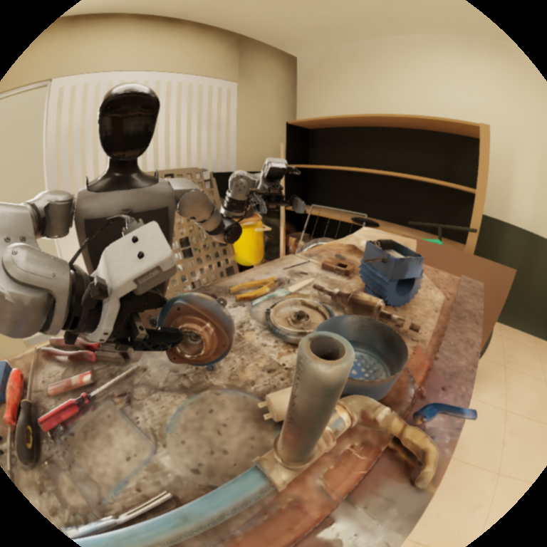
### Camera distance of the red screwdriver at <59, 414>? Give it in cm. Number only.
15.2

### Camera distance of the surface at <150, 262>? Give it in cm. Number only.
14.8

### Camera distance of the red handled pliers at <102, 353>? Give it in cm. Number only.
26.4

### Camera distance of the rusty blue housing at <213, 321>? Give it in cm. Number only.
25.4

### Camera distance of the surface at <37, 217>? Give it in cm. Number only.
20.7

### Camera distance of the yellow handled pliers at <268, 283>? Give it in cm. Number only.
48.2

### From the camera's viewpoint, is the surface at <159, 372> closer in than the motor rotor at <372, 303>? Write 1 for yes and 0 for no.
1

